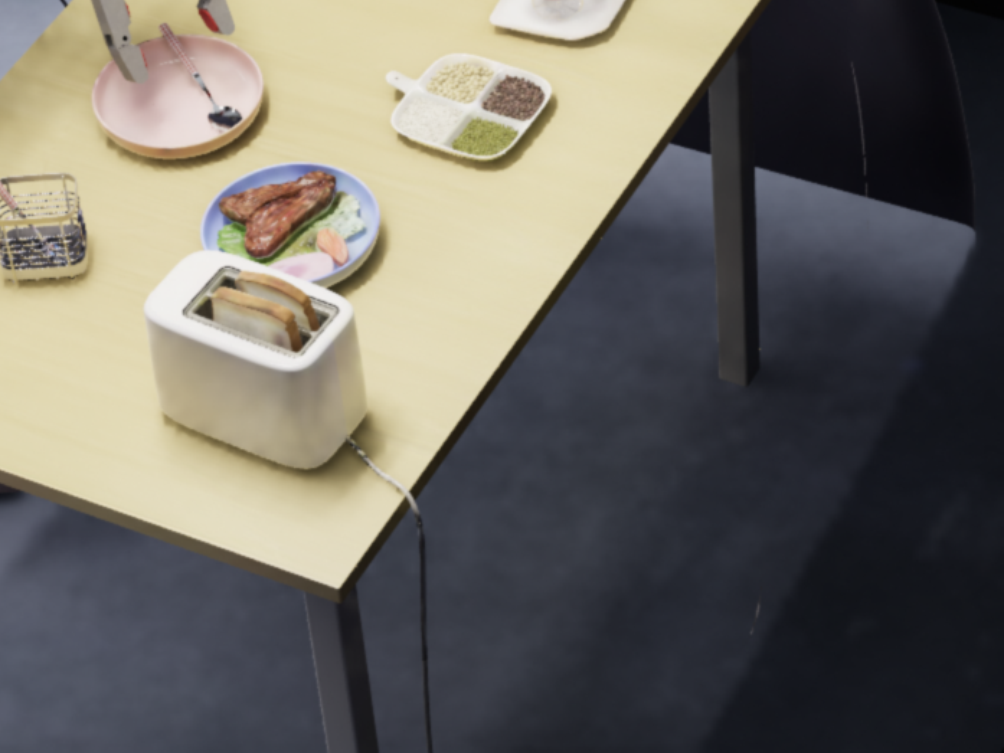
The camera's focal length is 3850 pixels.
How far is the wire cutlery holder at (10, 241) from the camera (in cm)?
443.7
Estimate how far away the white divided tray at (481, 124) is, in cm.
487.7
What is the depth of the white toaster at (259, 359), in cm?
425.3
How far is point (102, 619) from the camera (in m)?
5.06
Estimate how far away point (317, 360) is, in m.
4.11
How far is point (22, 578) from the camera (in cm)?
512.1
